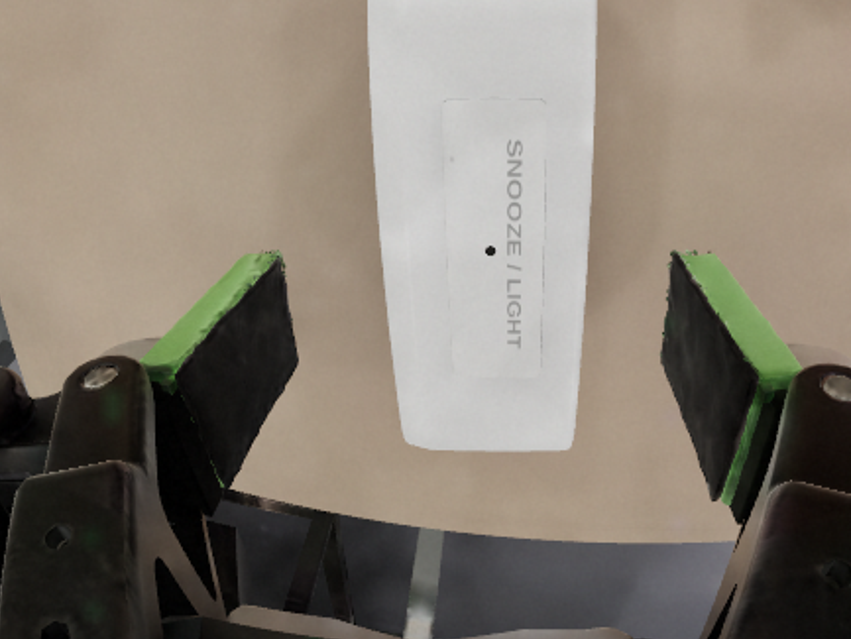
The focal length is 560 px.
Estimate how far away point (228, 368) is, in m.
0.071
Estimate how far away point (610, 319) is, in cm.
20.7
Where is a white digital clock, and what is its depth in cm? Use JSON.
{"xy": [437, 65], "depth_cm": 10.7}
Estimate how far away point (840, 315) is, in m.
0.207
